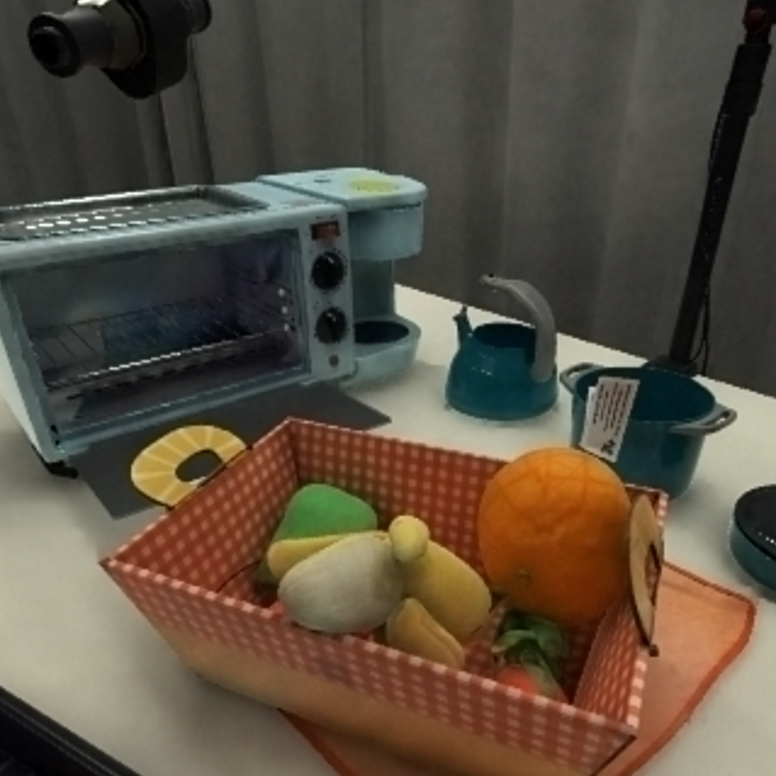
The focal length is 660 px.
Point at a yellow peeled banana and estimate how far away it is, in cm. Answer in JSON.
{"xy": [380, 577], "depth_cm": 29.3}
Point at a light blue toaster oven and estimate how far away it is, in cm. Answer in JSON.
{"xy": [232, 351], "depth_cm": 69.2}
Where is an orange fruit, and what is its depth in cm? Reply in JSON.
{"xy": [536, 546], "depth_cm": 33.8}
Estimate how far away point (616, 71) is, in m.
0.896
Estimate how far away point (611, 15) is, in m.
0.883
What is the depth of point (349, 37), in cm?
136.0
